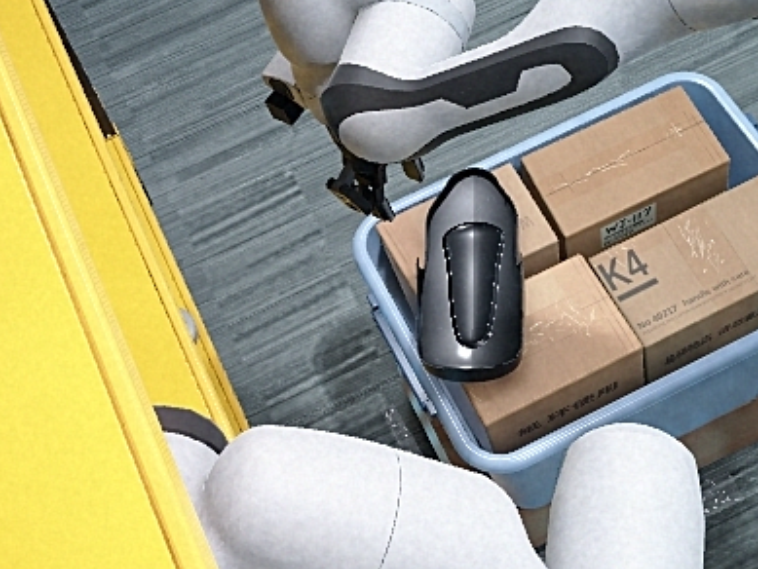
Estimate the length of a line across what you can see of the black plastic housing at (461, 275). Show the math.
True span ≈ 14.3 cm
Edges: (417, 275), (523, 275)
Span in pixels = 523 − 417 = 106 px
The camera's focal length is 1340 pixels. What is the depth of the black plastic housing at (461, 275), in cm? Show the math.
Distance = focal length × true span ÷ span in pixels = 1340 × 14.3 ÷ 106 = 180.8 cm
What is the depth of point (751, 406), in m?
2.060
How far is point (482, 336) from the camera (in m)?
1.767
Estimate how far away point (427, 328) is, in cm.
178.2
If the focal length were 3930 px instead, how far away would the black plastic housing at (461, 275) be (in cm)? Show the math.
Distance = focal length × true span ÷ span in pixels = 3930 × 14.3 ÷ 106 = 530.2 cm
